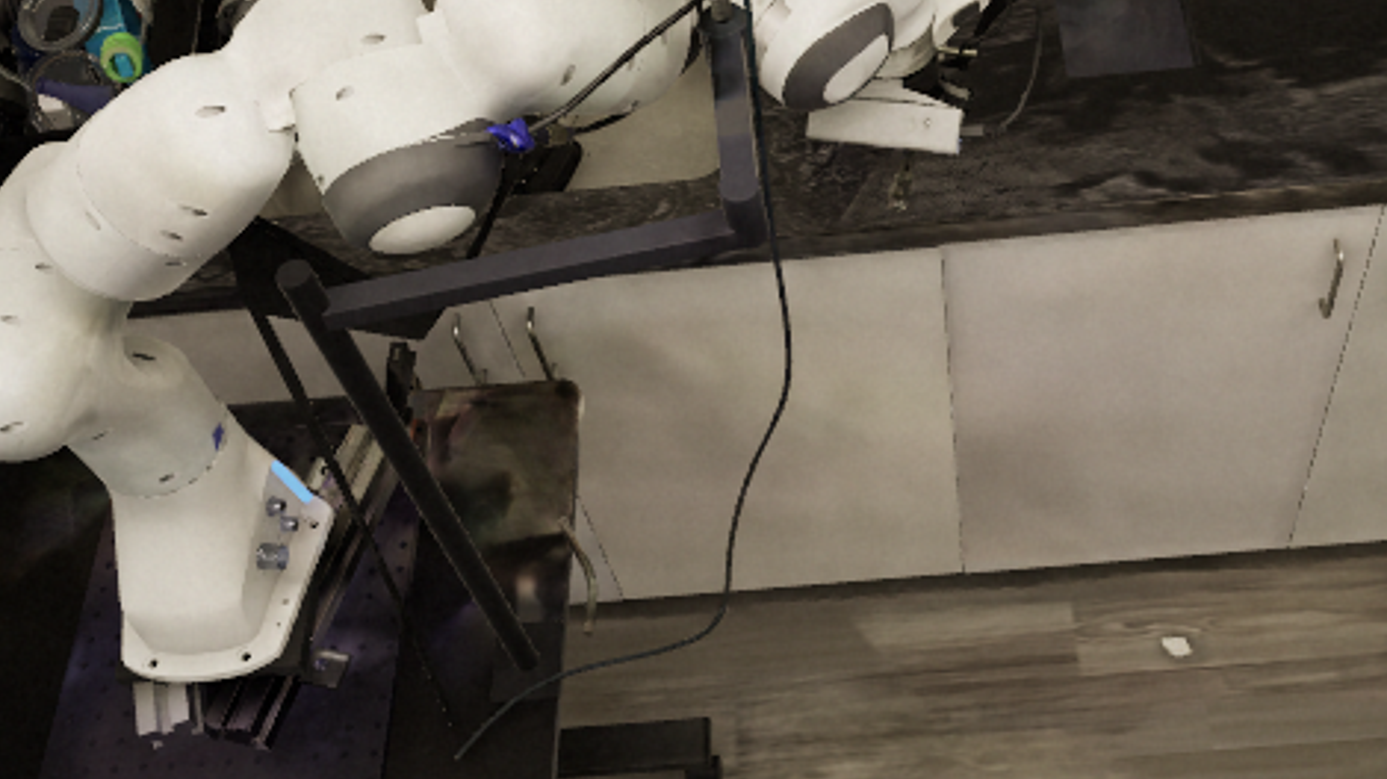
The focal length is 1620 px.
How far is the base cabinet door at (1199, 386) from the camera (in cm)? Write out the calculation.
True size ≈ 44.7 cm
Opposite edges: (953, 406), (1333, 376)
Size in pixels = sqrt((1333 - 953)^2 + (406 - 376)^2) = 381 px
Distance from the camera = focal length * true size / size in pixels = 1620 * 44.7 / 381 = 190.1 cm
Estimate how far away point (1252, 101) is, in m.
1.676
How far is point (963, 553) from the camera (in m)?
2.219
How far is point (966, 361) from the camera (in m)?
1.841
